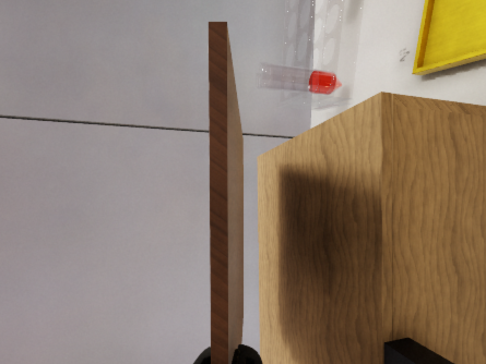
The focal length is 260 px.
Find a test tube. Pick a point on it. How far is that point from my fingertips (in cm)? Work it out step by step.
Where the fingertips would meet: at (228, 358), depth ≈ 9.6 cm
Test tube: at (288, 73), depth ≈ 31.0 cm
Ahead = object depth − fingertip depth = 31.0 − 9.6 = 21.4 cm
Right of the fingertips ≈ 5.3 cm
Down from the fingertips ≈ -21.5 cm
Distance = √(ahead² + right² + down²) = √(21.4² + 5.3² + (-21.5)²) = 30.8 cm
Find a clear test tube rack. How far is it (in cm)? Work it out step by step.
Location: (343, 27)
Opposite edges: (283, 44), (358, 51)
Span in the image = √((358 − 283)² + (51 − 44)²) = 75 px
True span ≈ 10.3 cm
Depth = focal length × true span ÷ span in the image = 260 × 10.3 ÷ 75 = 35.7 cm
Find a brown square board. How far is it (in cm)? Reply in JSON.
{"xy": [224, 314], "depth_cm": 7.3}
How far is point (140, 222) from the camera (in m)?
0.38
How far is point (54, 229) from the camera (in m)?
0.35
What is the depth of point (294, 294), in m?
0.21
